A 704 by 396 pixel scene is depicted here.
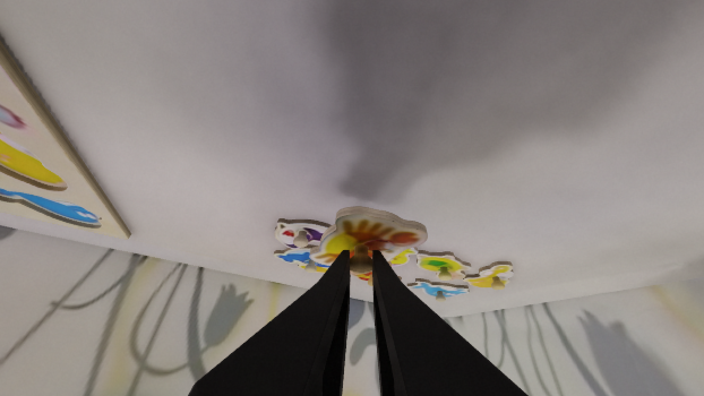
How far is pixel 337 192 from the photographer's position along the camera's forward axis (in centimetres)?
16.0

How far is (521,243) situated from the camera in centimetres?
19.8

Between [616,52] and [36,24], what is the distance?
0.673ft

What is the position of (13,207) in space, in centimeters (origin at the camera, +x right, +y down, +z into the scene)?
(-28.1, 0.8, 19.9)

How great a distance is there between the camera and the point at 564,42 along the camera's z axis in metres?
0.08

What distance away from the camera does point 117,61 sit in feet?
0.32

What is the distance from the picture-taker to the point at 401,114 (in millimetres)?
109

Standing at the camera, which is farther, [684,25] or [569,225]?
[569,225]

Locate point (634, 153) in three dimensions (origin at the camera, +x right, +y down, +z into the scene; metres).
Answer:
(0.133, -0.021, 0.117)

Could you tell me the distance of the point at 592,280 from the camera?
248 millimetres

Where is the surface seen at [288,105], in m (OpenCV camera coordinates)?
(-0.029, -0.041, 0.109)

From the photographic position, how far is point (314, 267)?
9.63 inches

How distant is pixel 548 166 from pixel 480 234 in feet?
0.25

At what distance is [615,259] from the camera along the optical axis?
20.8 centimetres

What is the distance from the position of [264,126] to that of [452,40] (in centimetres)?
8.7

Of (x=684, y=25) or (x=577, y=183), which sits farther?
(x=577, y=183)

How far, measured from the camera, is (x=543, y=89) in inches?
3.75

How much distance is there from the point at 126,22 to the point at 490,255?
0.27m

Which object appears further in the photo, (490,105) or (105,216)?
(105,216)

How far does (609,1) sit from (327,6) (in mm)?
84

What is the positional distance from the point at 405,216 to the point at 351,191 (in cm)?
4.7

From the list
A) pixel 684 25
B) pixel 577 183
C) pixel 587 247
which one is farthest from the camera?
pixel 587 247

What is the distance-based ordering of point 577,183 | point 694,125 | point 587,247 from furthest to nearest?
point 587,247, point 577,183, point 694,125
